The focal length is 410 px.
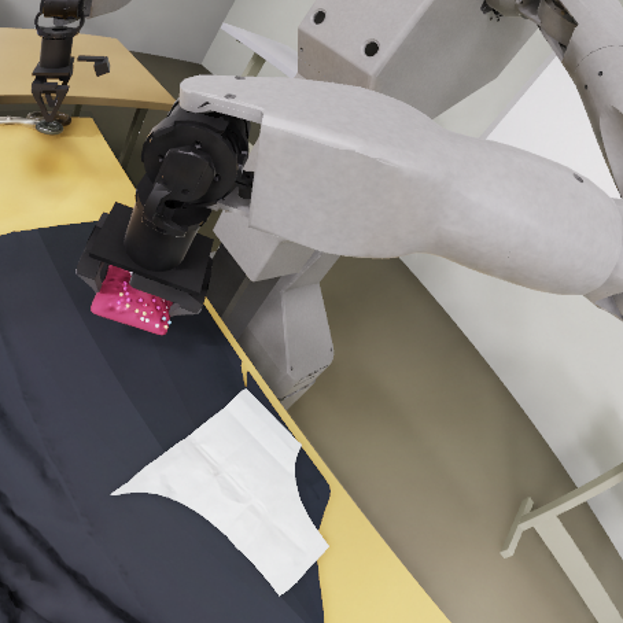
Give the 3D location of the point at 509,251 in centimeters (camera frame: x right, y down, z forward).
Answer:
(13.3, -4.1, 25.4)

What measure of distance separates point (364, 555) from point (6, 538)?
38.2 cm

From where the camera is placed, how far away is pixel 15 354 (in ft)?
1.152

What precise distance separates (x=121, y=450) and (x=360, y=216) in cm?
31.1

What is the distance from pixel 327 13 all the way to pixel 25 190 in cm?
53.5

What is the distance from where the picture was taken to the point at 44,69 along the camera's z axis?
19.97 inches

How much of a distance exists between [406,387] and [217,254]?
132.8cm

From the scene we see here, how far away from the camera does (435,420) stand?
189.0 centimetres

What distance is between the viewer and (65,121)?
641 millimetres

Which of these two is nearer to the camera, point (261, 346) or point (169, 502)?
point (169, 502)

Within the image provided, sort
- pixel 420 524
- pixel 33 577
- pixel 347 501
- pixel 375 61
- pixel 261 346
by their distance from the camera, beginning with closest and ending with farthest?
pixel 33 577 → pixel 347 501 → pixel 375 61 → pixel 261 346 → pixel 420 524

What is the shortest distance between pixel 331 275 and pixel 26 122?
177.4 centimetres

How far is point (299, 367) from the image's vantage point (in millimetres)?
1098

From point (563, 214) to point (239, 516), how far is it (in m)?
0.392

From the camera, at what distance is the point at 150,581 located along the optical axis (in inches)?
11.33

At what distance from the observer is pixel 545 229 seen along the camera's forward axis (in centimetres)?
24.1

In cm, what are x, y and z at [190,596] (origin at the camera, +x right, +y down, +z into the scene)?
(-10.9, 25.5, 29.6)

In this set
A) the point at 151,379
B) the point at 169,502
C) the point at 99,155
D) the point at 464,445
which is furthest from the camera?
the point at 464,445

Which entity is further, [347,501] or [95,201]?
[95,201]

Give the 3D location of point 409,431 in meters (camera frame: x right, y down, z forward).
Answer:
(0.437, 0.529, 1.736)

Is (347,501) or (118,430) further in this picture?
(347,501)

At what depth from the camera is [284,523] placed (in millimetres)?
397

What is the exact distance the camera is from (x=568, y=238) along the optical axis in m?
0.243
